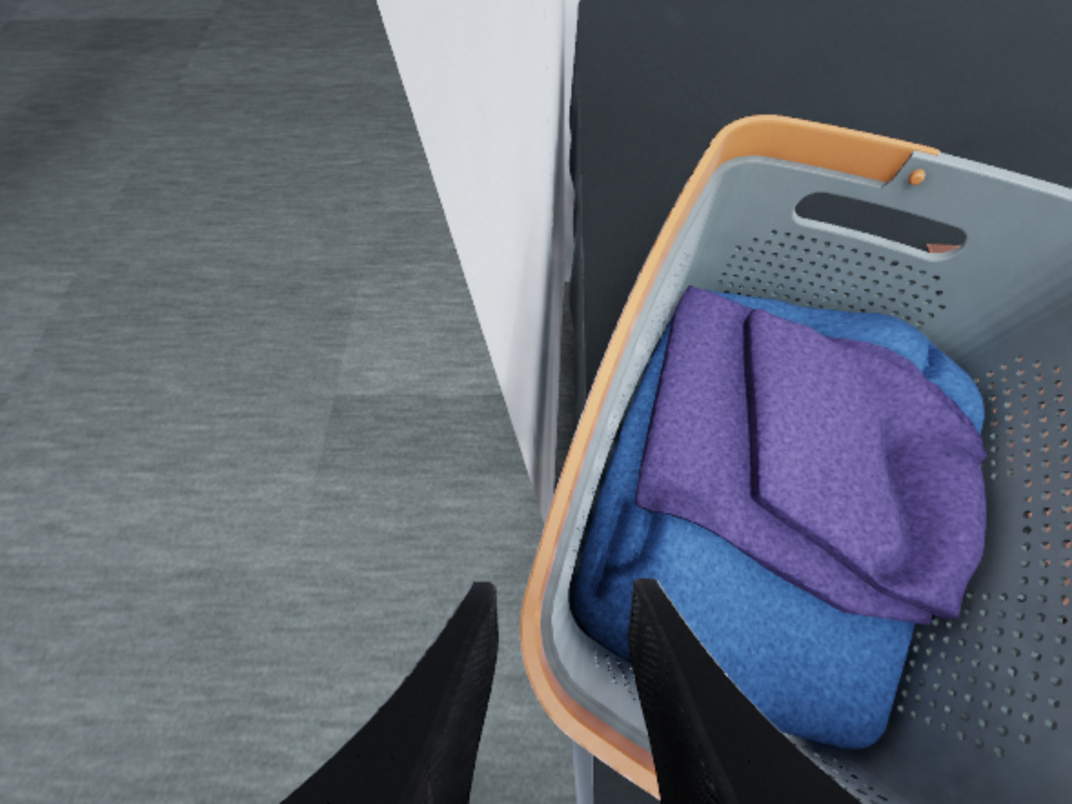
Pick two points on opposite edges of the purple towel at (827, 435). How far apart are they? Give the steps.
True span ≈ 18.8 cm
Edges: (782, 578), (858, 340)
Span in pixels = √((858 - 782)² + (578 - 340)²) = 250 px
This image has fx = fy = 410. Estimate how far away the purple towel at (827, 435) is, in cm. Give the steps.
Distance = focal length · true span / span in pixels = 410 · 18.8 / 250 = 30.8 cm
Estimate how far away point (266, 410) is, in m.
1.229
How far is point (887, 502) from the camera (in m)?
0.274
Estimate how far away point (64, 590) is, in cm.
105.3
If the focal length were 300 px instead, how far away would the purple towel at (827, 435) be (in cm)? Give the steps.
Distance = focal length · true span / span in pixels = 300 · 18.8 / 250 = 22.6 cm
